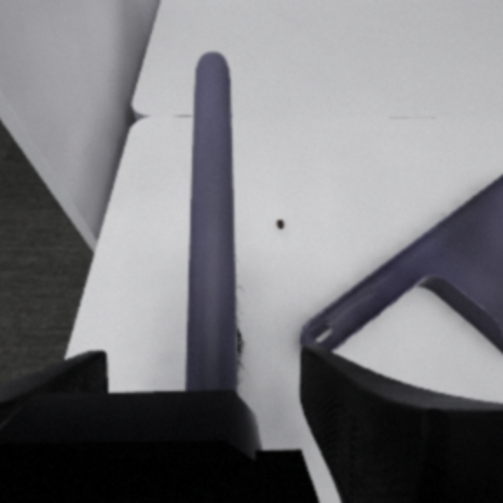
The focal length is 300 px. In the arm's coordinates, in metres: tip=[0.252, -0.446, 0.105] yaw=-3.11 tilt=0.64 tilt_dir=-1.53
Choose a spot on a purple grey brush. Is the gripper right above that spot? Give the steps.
Purple grey brush: pixel (213, 301)
Where the gripper would land: (209, 386)
Offset right in the image ~ 0.002 m
Offset up in the image ~ 0.042 m
Image right, in the arm's axes = (cos(yaw), sin(yaw)) = (cos(-3.11), sin(-3.11)) = (-1.000, -0.032)
Image up, in the arm's axes = (-sin(yaw), cos(yaw)) = (0.032, -1.000)
Move = offset right * image right + offset up * image up = 0.002 * (-1.000, -0.032) + 0.042 * (0.032, -1.000) = (-0.001, -0.042) m
Goal = tip + move = (0.252, -0.446) + (-0.001, -0.042) = (0.251, -0.488) m
Distance to move = sqrt((-0.001)**2 + (-0.042)**2) = 0.042 m
Lined up (within 0.02 m)? 0.042 >= 0.02, so no
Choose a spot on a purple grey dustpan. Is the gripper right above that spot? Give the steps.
Purple grey dustpan: pixel (474, 248)
Where the gripper would land: (209, 386)
Offset right in the image ~ 0.261 m
Offset up in the image ~ 0.141 m
Image right, in the arm's axes = (cos(yaw), sin(yaw)) = (cos(-3.11), sin(-3.11)) = (-1.000, -0.032)
Image up, in the arm's axes = (-sin(yaw), cos(yaw)) = (0.032, -1.000)
Move = offset right * image right + offset up * image up = 0.261 * (-1.000, -0.032) + 0.141 * (0.032, -1.000) = (-0.256, -0.149) m
Goal = tip + move = (0.252, -0.446) + (-0.256, -0.149) = (-0.004, -0.595) m
Distance to move = sqrt((-0.256)**2 + (-0.149)**2) = 0.296 m
Lined up (within 0.02 m)? 0.296 >= 0.02, so no
